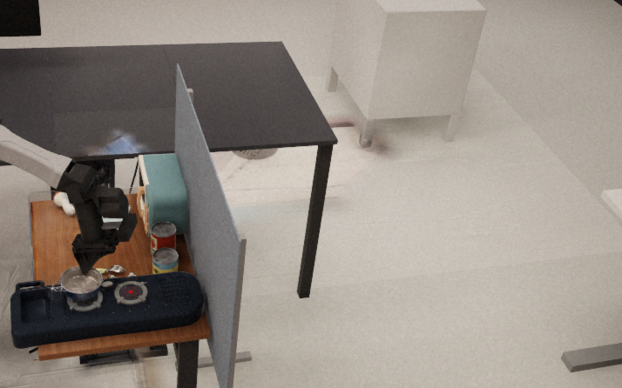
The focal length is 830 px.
the dark blue toy stove located at (185, 304) distance from lens: 2.03 metres.
lens-to-silver metal pot located at (71, 277) distance: 2.02 metres.
the tomato sauce can located at (164, 230) depth value: 2.21 metres.
lens-to-spot at pixel (496, 324) distance: 3.17 metres.
